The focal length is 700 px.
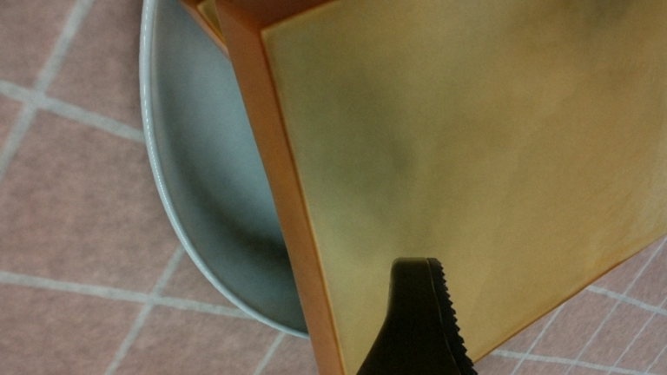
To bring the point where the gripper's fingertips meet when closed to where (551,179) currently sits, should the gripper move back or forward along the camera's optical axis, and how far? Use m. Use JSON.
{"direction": "forward", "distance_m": 0.027}

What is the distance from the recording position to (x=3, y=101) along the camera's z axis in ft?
0.42

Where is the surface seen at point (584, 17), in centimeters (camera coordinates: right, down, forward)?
(4.6, -3.1, 12.9)

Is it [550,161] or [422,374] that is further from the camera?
[550,161]

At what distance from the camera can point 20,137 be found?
0.13 metres

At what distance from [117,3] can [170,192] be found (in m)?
0.04

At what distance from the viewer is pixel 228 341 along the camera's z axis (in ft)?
0.64

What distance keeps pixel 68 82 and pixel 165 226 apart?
0.04m

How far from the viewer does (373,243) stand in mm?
130

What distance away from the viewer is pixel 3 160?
0.436 feet

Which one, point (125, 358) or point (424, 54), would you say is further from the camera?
point (125, 358)

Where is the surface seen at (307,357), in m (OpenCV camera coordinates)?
(-0.008, 0.052, 0.217)

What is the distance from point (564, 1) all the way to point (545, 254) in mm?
66

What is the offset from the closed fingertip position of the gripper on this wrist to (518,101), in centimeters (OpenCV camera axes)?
(-0.4, -3.5, 0.7)

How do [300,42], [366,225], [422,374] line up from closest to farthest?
[422,374], [300,42], [366,225]

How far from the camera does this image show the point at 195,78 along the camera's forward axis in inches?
5.59

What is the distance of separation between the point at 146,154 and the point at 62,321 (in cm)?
4.5

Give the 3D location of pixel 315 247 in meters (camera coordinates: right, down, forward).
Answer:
(-0.003, 0.010, 0.122)

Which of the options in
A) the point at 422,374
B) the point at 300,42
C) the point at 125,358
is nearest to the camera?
the point at 422,374

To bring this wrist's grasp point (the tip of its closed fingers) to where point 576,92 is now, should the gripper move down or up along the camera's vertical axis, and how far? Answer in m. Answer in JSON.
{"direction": "up", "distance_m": 0.037}

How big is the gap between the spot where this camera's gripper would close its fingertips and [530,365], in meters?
0.20

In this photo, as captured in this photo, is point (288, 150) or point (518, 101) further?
point (518, 101)

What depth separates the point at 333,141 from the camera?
0.11 m

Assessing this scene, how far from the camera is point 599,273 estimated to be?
0.19 meters

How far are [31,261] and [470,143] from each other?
93mm

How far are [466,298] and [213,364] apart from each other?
3.05 inches

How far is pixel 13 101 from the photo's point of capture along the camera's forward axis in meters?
0.13
